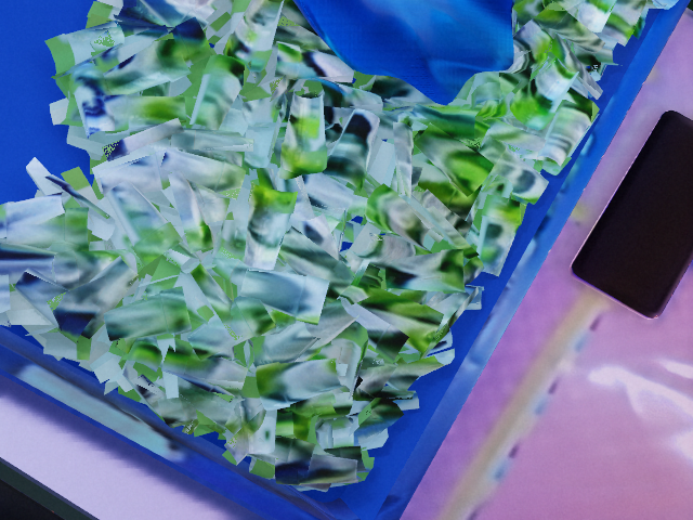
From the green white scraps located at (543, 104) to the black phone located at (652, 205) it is 0.15 meters.
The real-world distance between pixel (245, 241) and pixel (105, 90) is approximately 0.15 meters.
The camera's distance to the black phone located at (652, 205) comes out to 1.59 meters.
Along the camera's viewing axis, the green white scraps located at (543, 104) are 1.51 meters out.
